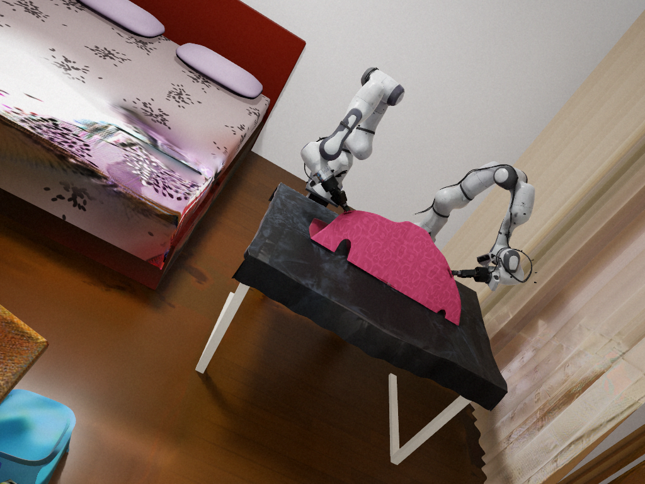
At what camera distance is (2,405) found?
1.545 metres

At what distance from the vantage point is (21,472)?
56.11 inches

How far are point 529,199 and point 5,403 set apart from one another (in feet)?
7.329

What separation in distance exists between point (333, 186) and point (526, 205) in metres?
0.914

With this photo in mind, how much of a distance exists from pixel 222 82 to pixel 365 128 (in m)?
1.607

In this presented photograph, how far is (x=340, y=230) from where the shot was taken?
7.355 feet

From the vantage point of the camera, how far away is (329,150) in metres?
2.119

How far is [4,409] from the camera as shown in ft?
5.048

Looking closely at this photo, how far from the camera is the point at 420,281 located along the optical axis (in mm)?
2300

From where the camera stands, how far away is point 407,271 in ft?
7.535

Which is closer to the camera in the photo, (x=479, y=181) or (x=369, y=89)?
(x=369, y=89)

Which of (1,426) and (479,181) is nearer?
(1,426)

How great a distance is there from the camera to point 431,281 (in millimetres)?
2313

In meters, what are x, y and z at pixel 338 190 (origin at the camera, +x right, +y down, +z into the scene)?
(0.073, -0.238, 2.234)

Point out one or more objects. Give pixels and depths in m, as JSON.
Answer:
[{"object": "pink garment", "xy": [405, 270], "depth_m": 2.296}]

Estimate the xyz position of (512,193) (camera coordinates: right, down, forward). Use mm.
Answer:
(911, -234, 2342)

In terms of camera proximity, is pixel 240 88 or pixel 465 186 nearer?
pixel 465 186

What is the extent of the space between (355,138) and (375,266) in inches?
25.80
